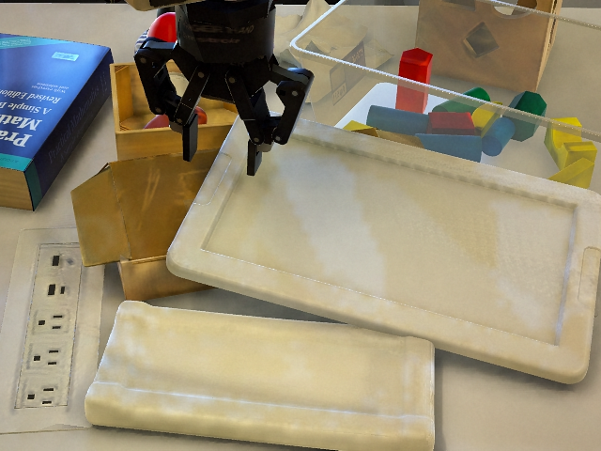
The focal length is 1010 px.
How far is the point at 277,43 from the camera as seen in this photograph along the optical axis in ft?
3.90

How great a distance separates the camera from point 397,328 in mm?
767

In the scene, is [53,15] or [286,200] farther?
[53,15]

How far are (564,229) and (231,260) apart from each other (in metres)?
0.28

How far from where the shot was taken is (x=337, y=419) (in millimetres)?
704

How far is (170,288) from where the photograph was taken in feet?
2.72

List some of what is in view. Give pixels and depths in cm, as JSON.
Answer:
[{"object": "white power strip", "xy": [41, 345], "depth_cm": 78.4}, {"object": "white bin lid", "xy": [438, 256], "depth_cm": 82.5}]

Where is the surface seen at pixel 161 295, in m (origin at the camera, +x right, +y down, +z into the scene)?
(-0.114, 0.057, 0.830)

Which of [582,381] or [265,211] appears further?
[265,211]

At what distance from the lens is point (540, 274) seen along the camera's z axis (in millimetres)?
819

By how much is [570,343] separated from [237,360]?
0.824 ft

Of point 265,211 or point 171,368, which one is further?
point 265,211

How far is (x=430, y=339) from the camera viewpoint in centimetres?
76.4

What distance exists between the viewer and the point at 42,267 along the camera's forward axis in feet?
2.81

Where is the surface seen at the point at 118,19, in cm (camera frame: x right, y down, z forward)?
(-22.1, -25.1, 123.2)

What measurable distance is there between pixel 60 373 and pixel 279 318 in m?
0.18

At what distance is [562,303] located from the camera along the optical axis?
797mm

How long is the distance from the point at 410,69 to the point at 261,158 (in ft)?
0.84
